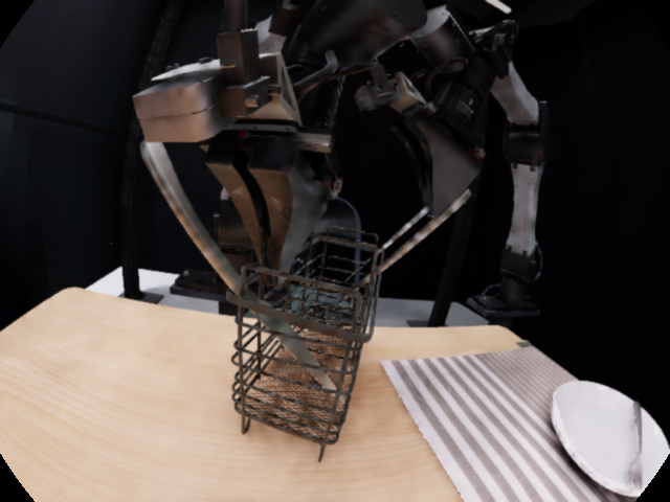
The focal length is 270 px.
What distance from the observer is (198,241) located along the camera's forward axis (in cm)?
13.0

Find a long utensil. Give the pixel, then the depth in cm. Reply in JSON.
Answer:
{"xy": [166, 181], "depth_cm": 12.0}

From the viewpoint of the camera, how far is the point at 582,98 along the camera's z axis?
85.1 cm

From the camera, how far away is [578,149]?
0.95m

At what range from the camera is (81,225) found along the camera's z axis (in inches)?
36.76

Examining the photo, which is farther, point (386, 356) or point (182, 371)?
point (386, 356)

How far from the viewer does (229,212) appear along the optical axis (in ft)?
1.20

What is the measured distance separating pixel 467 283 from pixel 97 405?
1.94 m

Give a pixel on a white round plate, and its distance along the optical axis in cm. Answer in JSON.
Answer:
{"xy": [582, 408], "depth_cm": 19.1}

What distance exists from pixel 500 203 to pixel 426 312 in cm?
101.6

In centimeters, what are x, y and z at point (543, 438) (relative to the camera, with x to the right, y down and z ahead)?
(21.2, 19.1, 16.7)

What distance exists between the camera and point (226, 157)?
5.09 inches

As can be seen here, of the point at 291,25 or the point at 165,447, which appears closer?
the point at 165,447

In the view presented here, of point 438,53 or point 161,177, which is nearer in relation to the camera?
point 161,177

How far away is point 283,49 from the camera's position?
0.16 m

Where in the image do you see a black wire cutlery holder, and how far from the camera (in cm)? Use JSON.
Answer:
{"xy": [297, 319], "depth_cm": 13.8}

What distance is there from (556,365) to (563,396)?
0.385 ft

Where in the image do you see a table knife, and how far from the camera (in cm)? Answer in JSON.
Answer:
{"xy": [462, 197], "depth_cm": 20.4}

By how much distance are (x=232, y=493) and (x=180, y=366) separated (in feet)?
0.49

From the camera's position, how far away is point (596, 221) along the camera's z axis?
836 millimetres

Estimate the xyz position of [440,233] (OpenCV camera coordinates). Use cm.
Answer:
(68.3, -11.2, 165.9)
